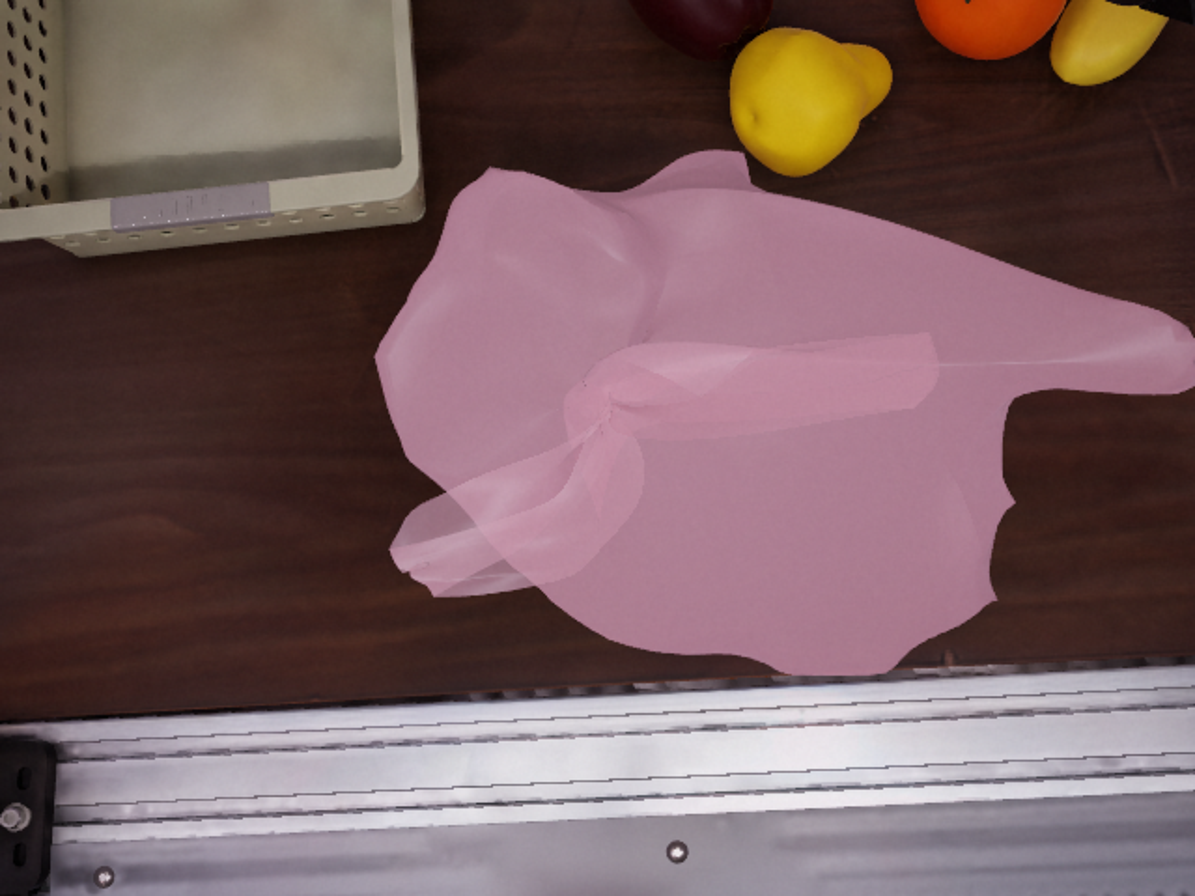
<question>Range to the pink crumpled sheet @ (785, 488)? (in mm) Number only.</question>
<answer>541</answer>
<question>To pick up the yellow pear, how wide is it across? (in mm) Number only.</question>
<answer>66</answer>
<question>The yellow pear is how far from the camera? (in mm) Number only.</question>
<answer>628</answer>
<question>Q: distance between the pink crumpled sheet @ (785, 488) and the yellow pear @ (787, 99)? (in mm) Number only.</question>
<answer>198</answer>
